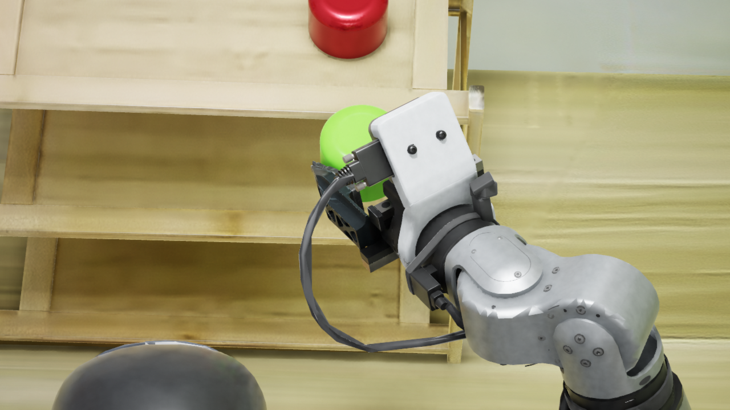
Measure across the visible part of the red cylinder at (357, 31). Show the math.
Real size ≈ 5.0 cm
Opposite edges: (308, 30), (386, 32)
Size in the image = sqrt((386 - 308)^2 + (32 - 30)^2) = 78 px
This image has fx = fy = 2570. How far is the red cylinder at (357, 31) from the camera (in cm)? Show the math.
Depth = focal length * real size / size in the image = 2570 * 5.0 / 78 = 164.7 cm
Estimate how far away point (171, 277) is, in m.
1.89
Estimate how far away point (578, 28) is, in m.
1.98
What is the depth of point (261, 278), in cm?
189.3
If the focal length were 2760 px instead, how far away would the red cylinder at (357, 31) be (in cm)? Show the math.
Depth = focal length * real size / size in the image = 2760 * 5.0 / 78 = 176.9 cm
